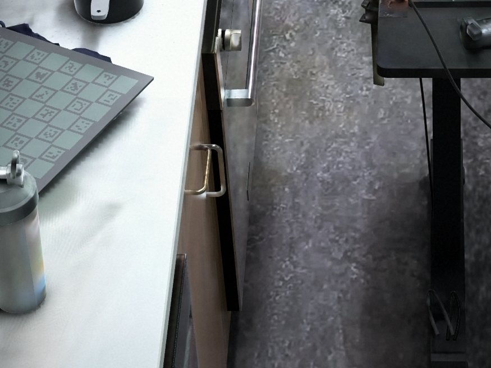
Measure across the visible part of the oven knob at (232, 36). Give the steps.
Physical span ≈ 3.8 cm
Opposite edges: (232, 29), (232, 51)
Apparent span = 51 - 29 = 22 px
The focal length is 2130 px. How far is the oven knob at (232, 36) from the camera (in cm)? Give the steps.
Depth = focal length · physical span / apparent span = 2130 · 3.8 / 22 = 367.9 cm
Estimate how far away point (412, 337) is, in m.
3.944
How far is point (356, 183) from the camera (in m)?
4.284
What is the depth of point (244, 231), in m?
3.882
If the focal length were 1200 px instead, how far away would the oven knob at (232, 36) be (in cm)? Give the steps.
Depth = focal length · physical span / apparent span = 1200 · 3.8 / 22 = 207.3 cm
